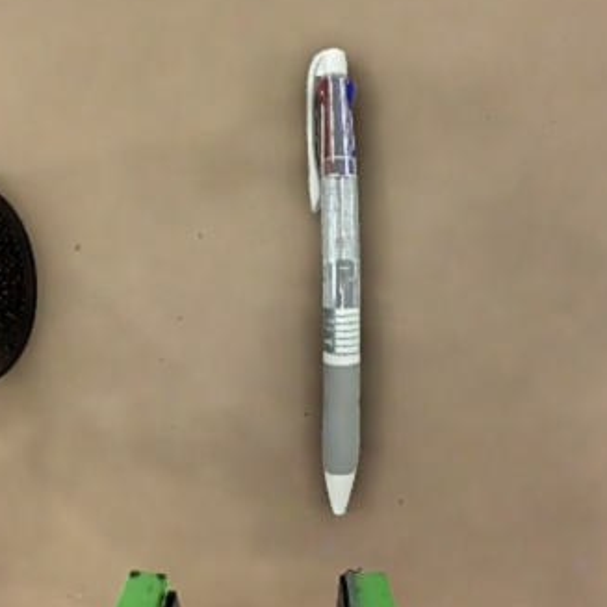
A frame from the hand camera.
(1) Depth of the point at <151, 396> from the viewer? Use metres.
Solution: 0.150 m
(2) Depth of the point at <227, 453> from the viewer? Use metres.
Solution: 0.150 m
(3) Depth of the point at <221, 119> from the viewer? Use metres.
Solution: 0.139 m
